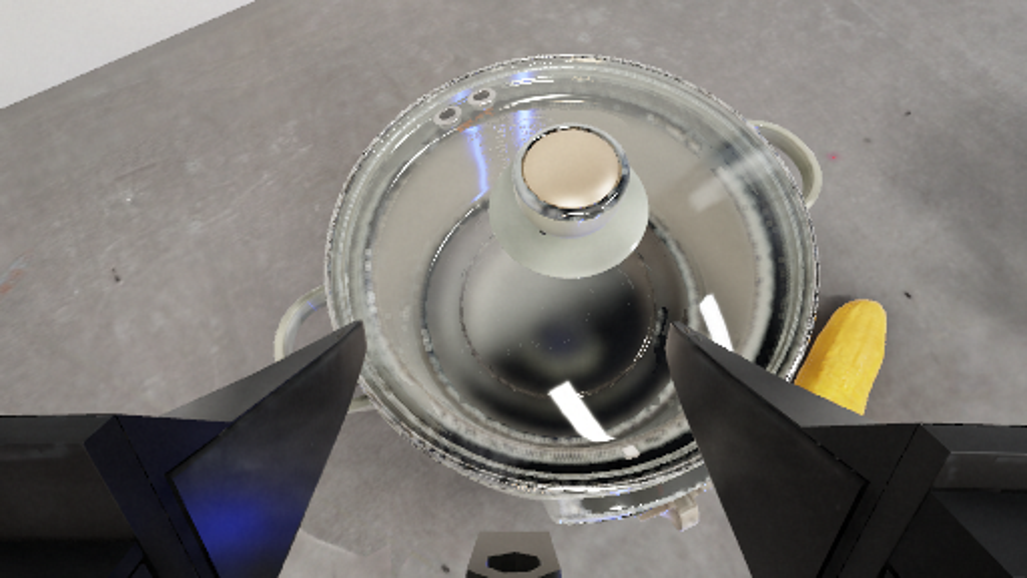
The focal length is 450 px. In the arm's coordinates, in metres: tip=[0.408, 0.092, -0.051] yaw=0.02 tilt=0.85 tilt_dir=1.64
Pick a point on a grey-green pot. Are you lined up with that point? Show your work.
Grey-green pot: at (680, 504)
Where the gripper would land if lowered straight down: (522, 371)
Offset right in the picture ≈ 0.069 m
Offset up in the picture ≈ -0.050 m
Picture right, in the arm's axes = (cos(yaw), sin(yaw)) = (cos(0.02), sin(0.02)) = (1.000, 0.020)
Picture up, in the arm's axes = (-sin(yaw), cos(yaw)) = (-0.020, 1.000)
Move = offset right * picture right + offset up * picture up = 0.069 * (1.000, 0.020) + (-0.050) * (-0.020, 1.000) = (0.070, -0.049) m
New position = tip + move = (0.408, 0.092) + (0.070, -0.049) = (0.478, 0.043) m
Distance to move = sqrt(0.070^2 + (-0.049)^2) = 0.085 m
Lined up (within 0.02 m)? 0.085 >= 0.02, so no
